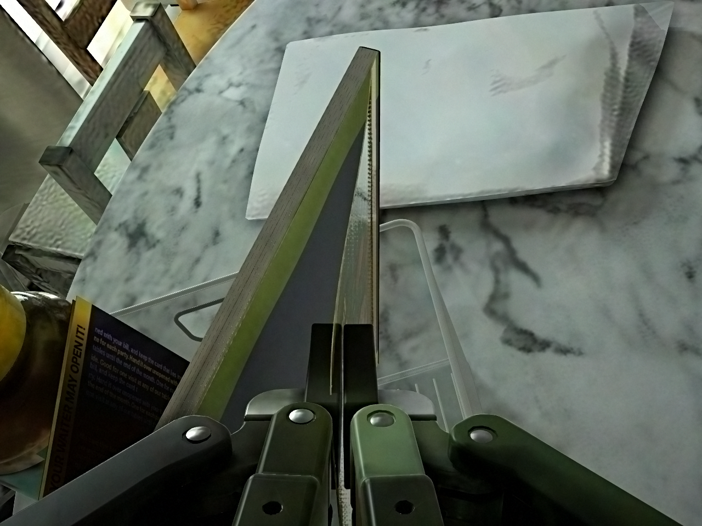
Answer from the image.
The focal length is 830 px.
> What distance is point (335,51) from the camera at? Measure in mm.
563
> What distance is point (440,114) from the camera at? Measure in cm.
50.8
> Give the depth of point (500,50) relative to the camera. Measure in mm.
519
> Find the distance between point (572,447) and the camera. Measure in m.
0.394
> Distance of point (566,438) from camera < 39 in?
Yes
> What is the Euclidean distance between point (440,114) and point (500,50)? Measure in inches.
2.3
